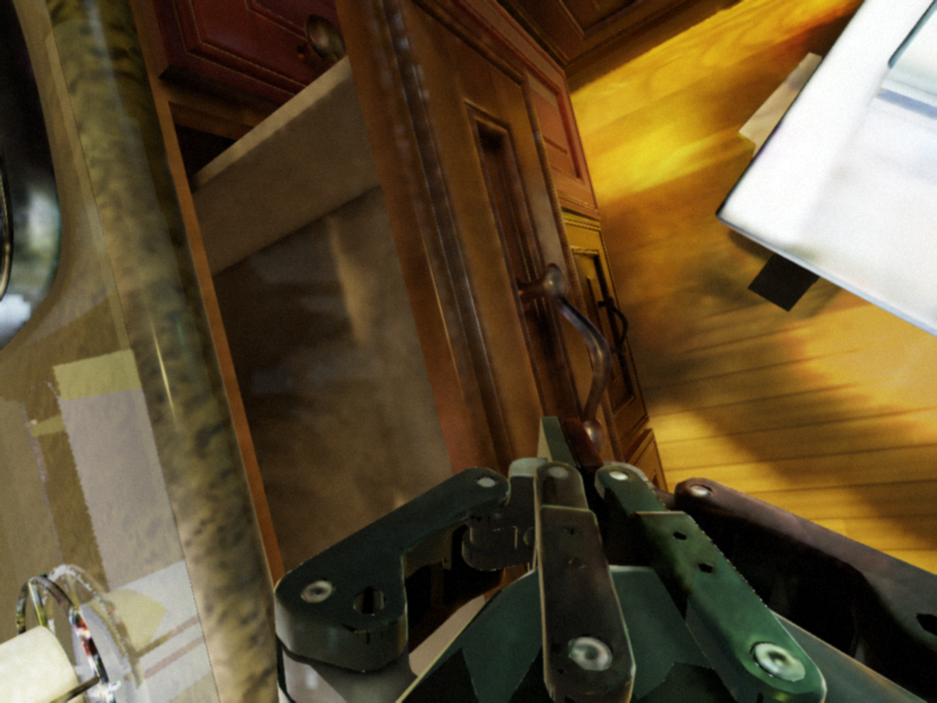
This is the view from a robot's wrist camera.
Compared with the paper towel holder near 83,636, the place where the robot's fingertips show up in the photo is higher.
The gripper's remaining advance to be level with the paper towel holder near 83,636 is 3.4 centimetres.
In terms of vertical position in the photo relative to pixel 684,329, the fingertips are further down.
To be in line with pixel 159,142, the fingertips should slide 16.6 centimetres left.
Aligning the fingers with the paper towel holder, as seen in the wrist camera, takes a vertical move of 12.3 centimetres down.
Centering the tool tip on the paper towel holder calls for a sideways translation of 22.3 centimetres left.
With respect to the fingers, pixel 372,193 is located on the left.
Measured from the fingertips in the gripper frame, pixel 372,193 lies 10.6 centimetres left, 9.6 centimetres up and 21.0 centimetres forward.
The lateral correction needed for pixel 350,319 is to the left.
